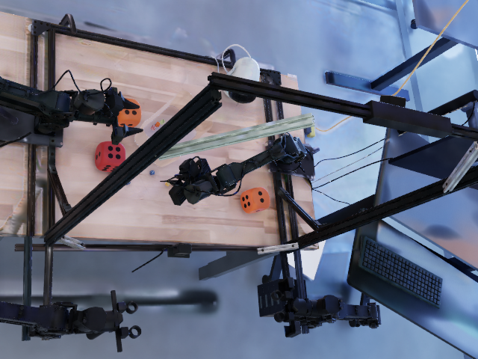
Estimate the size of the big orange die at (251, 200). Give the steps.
Real span ≈ 11.0 cm
Endpoints: (241, 204), (269, 195)
Span in pixels = √((269 − 241)² + (204 − 195)²) = 29 px
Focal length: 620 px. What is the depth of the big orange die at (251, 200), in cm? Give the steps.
Distance = focal length × real span ÷ span in pixels = 620 × 11.0 ÷ 29 = 235.2 cm
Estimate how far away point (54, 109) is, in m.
1.77
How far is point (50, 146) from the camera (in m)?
1.94
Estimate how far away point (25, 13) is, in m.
3.02
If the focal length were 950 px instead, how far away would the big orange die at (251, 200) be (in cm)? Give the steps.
Distance = focal length × real span ÷ span in pixels = 950 × 11.0 ÷ 29 = 360.3 cm
